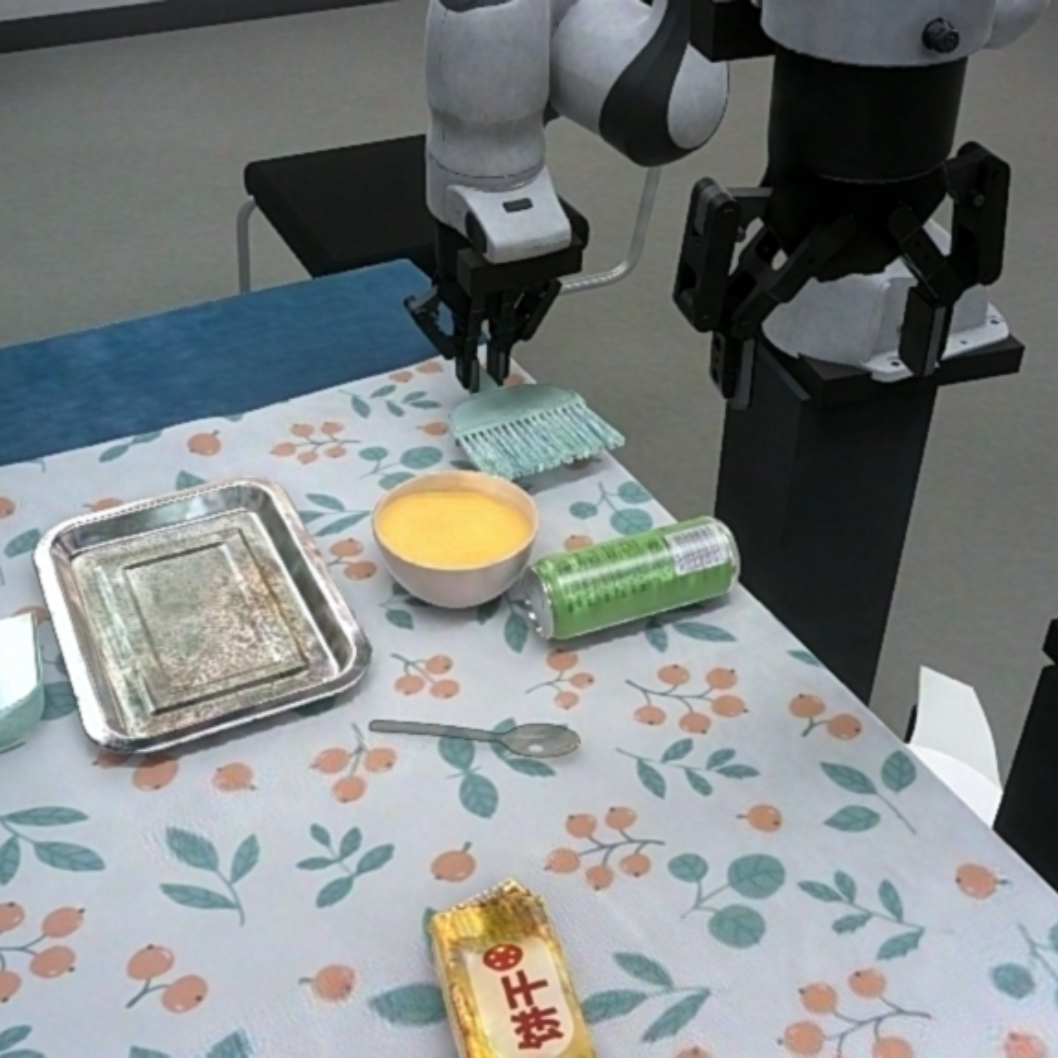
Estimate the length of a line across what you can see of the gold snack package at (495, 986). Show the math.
Real size ≈ 6.7 cm
Opposite edges: (444, 1003), (565, 963)
Size in pixels = √((565 − 444)² + (1003 − 963)²) = 127 px
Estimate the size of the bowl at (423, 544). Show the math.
Real size ≈ 11.1 cm
Opposite edges: (374, 539), (535, 539)
Size in pixels = 535 − 374 = 161 px
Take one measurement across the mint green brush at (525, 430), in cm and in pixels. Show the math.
Real size ≈ 12.9 cm
Opposite edges: (452, 411), (600, 450)
Size in pixels = √((600 − 452)² + (450 − 411)²) = 153 px
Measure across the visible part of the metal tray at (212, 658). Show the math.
Real size ≈ 18.7 cm
Opposite edges: (60, 651), (328, 567)
Size in pixels = √((328 − 60)² + (651 − 567)²) = 281 px
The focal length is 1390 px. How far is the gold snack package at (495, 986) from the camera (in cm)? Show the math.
Depth = focal length × real size ÷ size in pixels = 1390 × 6.7 ÷ 127 = 73.3 cm
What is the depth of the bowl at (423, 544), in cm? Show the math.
Depth = focal length × real size ÷ size in pixels = 1390 × 11.1 ÷ 161 = 95.8 cm
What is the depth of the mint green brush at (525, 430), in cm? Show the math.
Depth = focal length × real size ÷ size in pixels = 1390 × 12.9 ÷ 153 = 117.2 cm
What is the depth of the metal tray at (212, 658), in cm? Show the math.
Depth = focal length × real size ÷ size in pixels = 1390 × 18.7 ÷ 281 = 92.5 cm
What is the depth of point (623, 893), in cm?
78.6
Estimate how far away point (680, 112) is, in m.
0.949
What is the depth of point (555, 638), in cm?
95.9
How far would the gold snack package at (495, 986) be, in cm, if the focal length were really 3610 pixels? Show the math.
Depth = focal length × real size ÷ size in pixels = 3610 × 6.7 ÷ 127 = 190.4 cm
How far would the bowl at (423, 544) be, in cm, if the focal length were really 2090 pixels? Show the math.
Depth = focal length × real size ÷ size in pixels = 2090 × 11.1 ÷ 161 = 144.1 cm
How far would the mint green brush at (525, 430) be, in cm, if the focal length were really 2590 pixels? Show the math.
Depth = focal length × real size ÷ size in pixels = 2590 × 12.9 ÷ 153 = 218.4 cm
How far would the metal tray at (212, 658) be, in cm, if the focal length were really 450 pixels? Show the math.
Depth = focal length × real size ÷ size in pixels = 450 × 18.7 ÷ 281 = 29.9 cm
